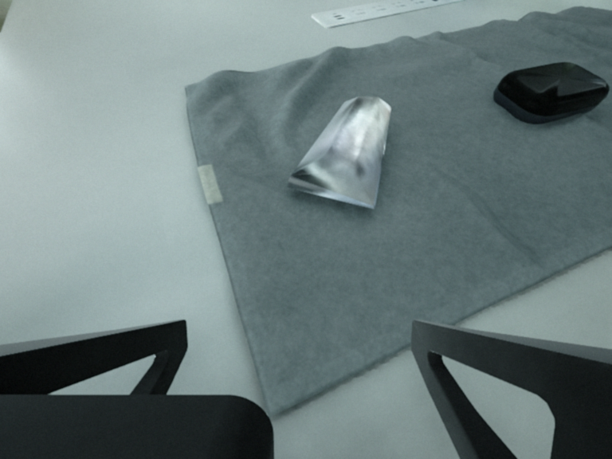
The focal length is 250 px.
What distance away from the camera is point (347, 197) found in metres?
0.184

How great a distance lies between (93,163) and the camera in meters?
0.229

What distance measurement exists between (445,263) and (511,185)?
108 millimetres

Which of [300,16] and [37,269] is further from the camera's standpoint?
[300,16]

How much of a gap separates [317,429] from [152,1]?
664 mm

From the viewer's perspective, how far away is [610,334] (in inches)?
6.07

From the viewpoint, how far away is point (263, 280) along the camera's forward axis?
0.165 metres

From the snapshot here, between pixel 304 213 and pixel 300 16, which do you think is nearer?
pixel 304 213

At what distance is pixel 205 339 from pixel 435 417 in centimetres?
13.5

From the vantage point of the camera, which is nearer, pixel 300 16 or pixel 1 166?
pixel 1 166

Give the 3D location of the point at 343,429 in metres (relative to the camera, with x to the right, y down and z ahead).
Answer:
(0.019, 0.103, 0.129)

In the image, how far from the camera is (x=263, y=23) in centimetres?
39.9

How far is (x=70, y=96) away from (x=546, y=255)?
0.487 metres

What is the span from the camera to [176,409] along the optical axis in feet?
0.102

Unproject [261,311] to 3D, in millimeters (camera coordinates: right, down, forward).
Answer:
(-27, 51, 154)

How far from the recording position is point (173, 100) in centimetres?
28.4

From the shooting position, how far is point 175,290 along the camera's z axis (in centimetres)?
16.7
